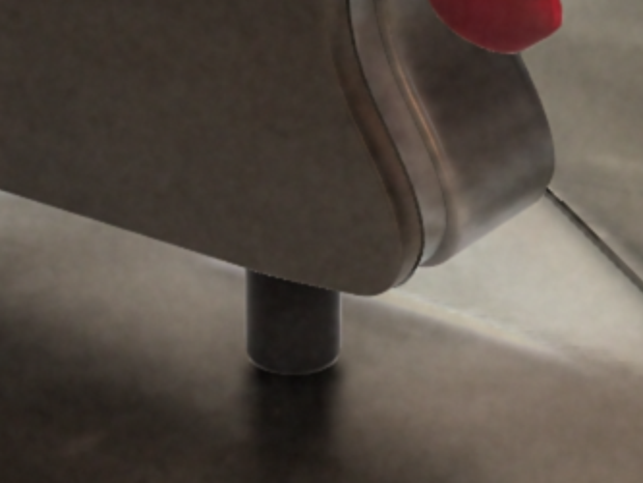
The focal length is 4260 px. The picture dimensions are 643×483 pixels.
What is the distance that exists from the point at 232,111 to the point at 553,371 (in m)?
0.082

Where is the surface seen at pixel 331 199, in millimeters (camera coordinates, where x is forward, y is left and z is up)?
(752, -2, 7)

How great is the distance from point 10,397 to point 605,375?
11.0 centimetres

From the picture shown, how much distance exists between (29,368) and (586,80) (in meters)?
0.165

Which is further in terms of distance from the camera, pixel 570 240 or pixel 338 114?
pixel 570 240

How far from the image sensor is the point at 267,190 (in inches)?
29.92

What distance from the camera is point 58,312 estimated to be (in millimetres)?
812

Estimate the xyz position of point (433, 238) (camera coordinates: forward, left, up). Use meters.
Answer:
(0.756, -0.020, 0.001)

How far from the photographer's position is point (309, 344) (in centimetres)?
78.5

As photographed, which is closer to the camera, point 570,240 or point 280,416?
point 280,416

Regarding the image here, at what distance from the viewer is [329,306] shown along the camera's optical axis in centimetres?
78.4

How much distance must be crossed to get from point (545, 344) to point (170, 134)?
85 mm

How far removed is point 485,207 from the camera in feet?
2.503

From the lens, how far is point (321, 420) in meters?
0.774

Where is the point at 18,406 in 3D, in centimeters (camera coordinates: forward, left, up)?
(77.8, 5.5, -3.0)

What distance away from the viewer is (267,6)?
0.744 m

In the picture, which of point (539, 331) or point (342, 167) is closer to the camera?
point (342, 167)

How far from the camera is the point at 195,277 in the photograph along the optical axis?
0.825 metres

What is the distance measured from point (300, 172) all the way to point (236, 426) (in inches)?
1.98

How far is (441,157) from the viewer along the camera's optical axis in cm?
75.4
